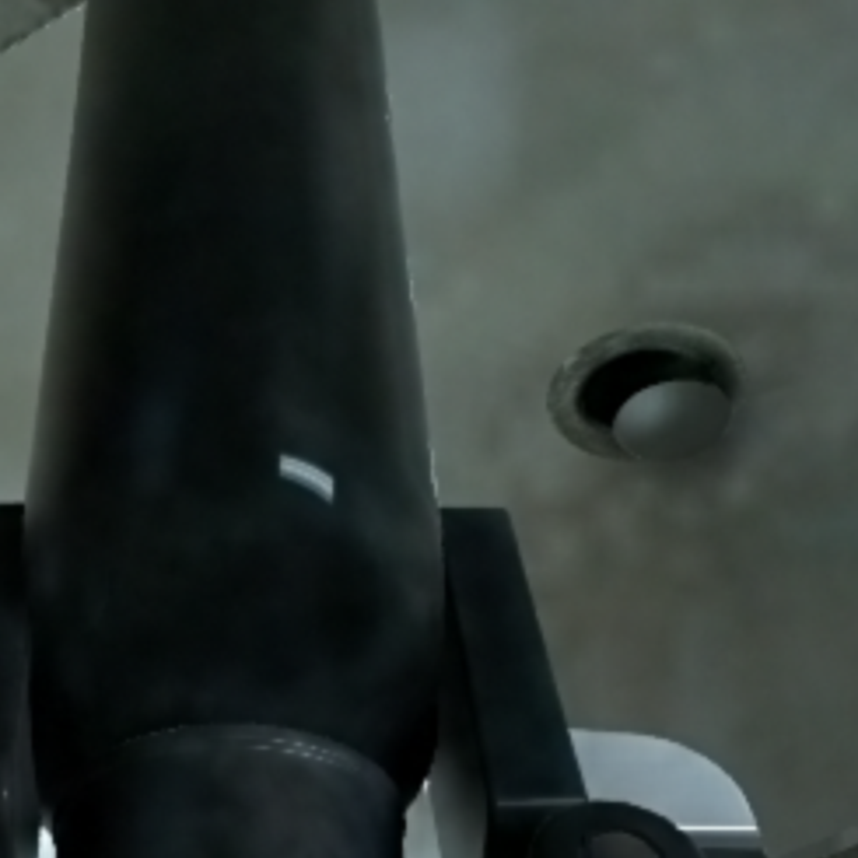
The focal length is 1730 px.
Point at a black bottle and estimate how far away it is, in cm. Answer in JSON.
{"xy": [285, 495], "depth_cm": 12.7}
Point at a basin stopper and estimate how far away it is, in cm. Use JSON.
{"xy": [667, 411], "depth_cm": 54.3}
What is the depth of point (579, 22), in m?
0.439
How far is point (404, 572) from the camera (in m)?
0.132
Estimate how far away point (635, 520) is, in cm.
58.2
